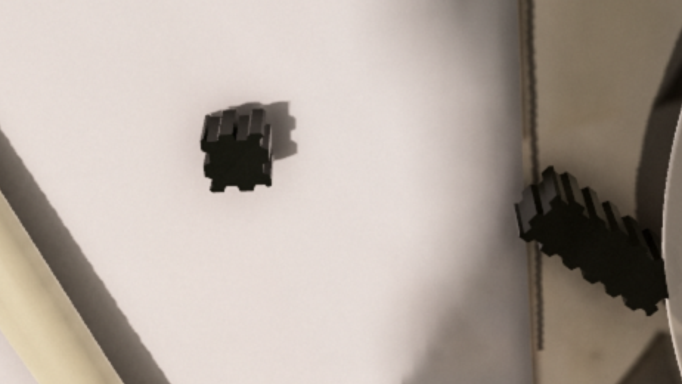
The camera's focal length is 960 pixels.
Can you measure the spot at (644, 16) to the small black block near (226, 142)?
Answer:
The distance is about 1.7 inches.
Less than 9.3 inches between the lens and the small black block near (226, 142)? True or false?
Answer:
True
distance from camera to the spot at (138, 343)?
Answer:
Depth: 4.8 inches.
What is the true 3D distance from the spot at (408, 124) to the spot at (138, 343)?
Answer:
My estimate is 1.8 inches.
camera to the spot at (644, 16) distance pls
Answer:
Depth: 3.8 inches.
Report the depth value at the spot at (408, 124).
Answer:
Around 4.1 inches.
